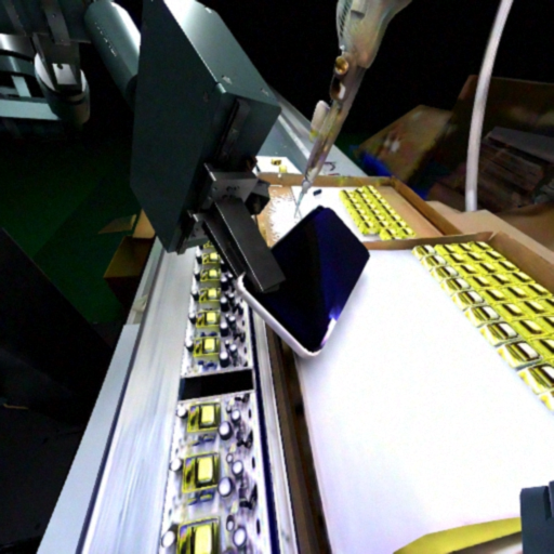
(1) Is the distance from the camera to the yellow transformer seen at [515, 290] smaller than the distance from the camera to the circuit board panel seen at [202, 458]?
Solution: No
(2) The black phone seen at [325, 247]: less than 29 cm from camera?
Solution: Yes
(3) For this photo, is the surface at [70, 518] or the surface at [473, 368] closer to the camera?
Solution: That would be the surface at [473, 368].
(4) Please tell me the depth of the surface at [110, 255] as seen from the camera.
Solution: The surface at [110, 255] sits about 148.4 cm away.
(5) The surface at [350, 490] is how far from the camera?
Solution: 12.8 cm or so.
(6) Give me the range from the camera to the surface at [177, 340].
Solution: It's roughly 25.1 cm from the lens.
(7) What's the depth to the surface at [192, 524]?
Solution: I'd estimate 14.9 cm.
